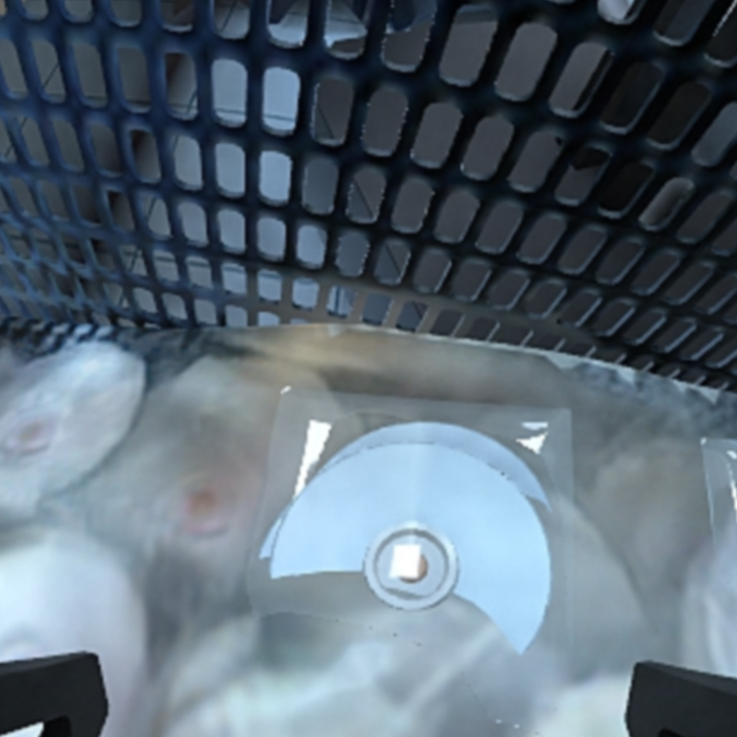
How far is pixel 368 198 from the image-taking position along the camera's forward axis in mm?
591

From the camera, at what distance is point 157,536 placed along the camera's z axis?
6.40 inches

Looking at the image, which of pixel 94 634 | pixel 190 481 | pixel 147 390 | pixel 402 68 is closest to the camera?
pixel 402 68

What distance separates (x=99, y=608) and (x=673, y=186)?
2.042 feet

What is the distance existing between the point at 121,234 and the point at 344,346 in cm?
8.6

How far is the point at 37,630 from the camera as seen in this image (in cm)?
13.8

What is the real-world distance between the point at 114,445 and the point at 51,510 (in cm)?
3.3

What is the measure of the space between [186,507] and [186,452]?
0.022m

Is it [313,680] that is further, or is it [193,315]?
[193,315]

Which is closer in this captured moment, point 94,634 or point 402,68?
point 402,68

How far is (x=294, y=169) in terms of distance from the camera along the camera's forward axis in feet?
0.498

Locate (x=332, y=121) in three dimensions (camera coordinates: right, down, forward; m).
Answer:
(-0.042, -0.274, 0.621)

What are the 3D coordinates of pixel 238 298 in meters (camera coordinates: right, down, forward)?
(-0.048, -0.025, 0.214)

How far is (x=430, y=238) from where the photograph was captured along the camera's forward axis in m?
0.170

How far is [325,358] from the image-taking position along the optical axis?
0.196 m

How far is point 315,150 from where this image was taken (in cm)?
14.4

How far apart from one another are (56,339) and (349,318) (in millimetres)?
134

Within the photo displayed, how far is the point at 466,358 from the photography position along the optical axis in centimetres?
19.6

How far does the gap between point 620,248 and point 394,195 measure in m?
0.543

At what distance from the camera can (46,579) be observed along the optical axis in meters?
0.148

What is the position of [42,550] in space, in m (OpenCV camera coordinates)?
(-0.097, 0.056, 0.154)

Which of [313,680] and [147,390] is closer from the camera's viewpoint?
[313,680]

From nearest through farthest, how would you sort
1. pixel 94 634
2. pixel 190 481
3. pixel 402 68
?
pixel 402 68 → pixel 94 634 → pixel 190 481
